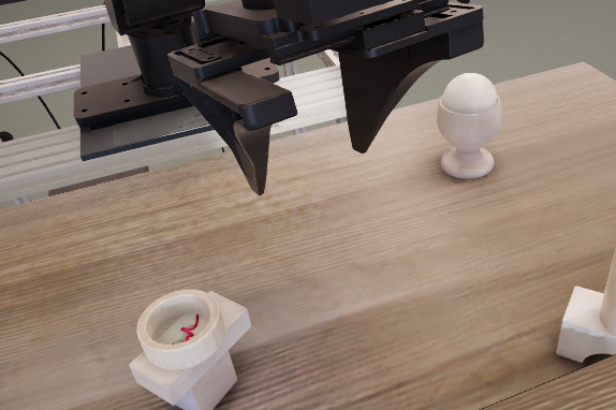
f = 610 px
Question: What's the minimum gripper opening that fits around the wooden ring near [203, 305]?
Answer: around 1.6 inches

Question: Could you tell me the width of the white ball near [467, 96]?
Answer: around 1.5 inches

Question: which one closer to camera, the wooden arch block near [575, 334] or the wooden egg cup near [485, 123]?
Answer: the wooden arch block

